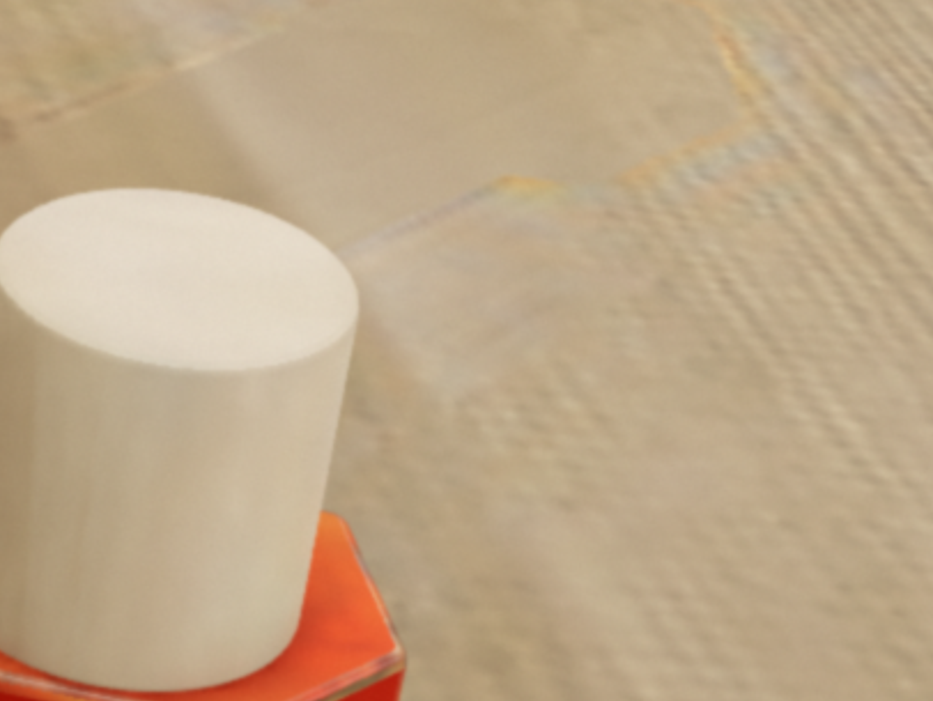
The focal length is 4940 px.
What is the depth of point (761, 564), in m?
0.512
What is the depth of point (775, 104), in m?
0.617
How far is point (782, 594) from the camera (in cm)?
50.7
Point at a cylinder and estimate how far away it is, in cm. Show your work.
Pixel: (76, 568)
Opposite edges: (108, 689), (190, 193)
Apparent size = sqrt((190 - 108)^2 + (689 - 193)^2) = 503 px
Physical size: about 4.1 cm
Distance from the camera = focal length * physical size / apparent size = 4940 * 4.1 / 503 = 40.3 cm
